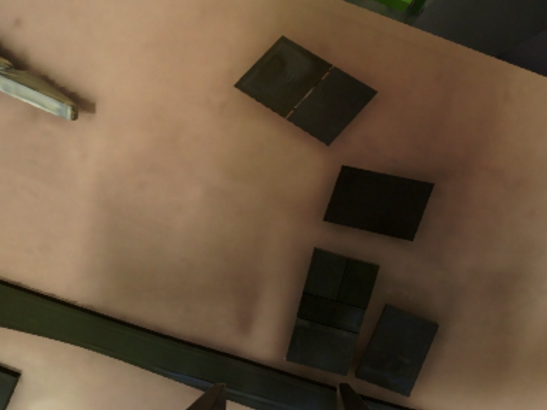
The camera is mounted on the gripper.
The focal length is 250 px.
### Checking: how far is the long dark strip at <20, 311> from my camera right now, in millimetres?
127

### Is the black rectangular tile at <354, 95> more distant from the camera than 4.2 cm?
yes

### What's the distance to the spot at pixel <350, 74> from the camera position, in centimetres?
9.4

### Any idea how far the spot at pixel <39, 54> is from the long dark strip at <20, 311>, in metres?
0.110

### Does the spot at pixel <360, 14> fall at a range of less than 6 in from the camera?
yes

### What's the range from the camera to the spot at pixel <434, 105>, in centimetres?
9.3

